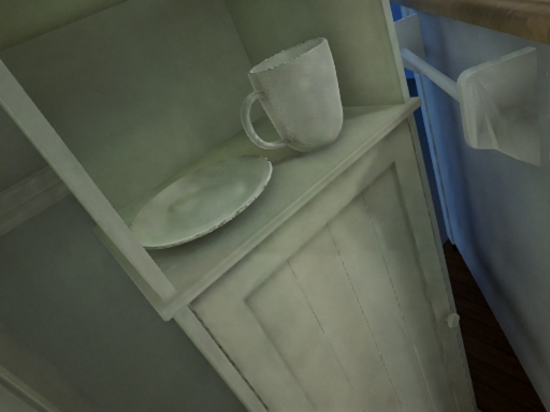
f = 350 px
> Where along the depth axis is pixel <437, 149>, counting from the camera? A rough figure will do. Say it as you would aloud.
one hundred five centimetres
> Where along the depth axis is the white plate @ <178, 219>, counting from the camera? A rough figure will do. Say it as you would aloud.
forty-one centimetres
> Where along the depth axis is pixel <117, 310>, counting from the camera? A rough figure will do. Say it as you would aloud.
sixty centimetres
